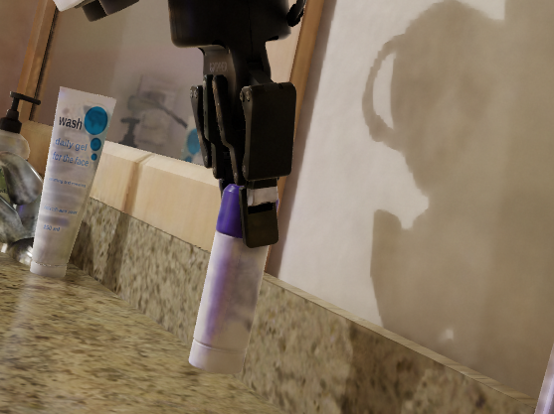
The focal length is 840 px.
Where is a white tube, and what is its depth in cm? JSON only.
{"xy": [75, 119], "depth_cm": 87.6}
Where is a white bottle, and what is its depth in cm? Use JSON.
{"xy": [225, 313], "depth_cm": 51.1}
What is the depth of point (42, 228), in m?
0.86
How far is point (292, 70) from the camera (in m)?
0.66
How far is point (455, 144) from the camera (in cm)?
51.6
